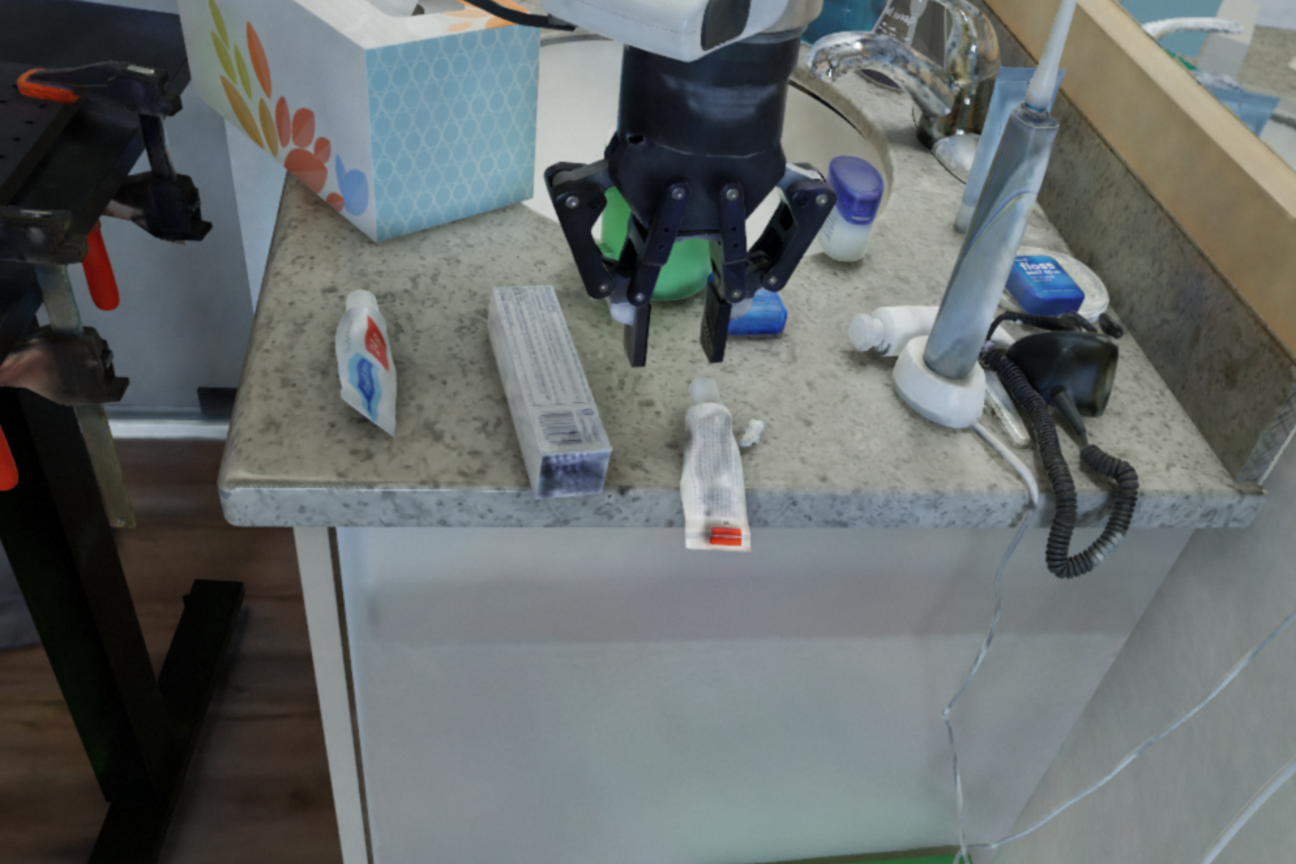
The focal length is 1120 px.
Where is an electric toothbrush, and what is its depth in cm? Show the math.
Location: (996, 201)
Endpoints: (943, 376), (1038, 112)
Size in pixels = sqrt((1038 - 943)^2 + (376 - 112)^2) = 281 px
Actual size: about 15.2 cm
Depth = focal length * actual size / size in pixels = 1120 * 15.2 / 281 = 60.6 cm
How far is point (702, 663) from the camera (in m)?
0.730
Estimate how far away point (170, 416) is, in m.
1.729
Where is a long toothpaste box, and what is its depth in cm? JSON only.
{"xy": [537, 375], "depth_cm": 57.3}
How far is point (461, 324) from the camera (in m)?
0.644
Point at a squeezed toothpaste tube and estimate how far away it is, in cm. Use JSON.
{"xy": [356, 343], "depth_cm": 58.1}
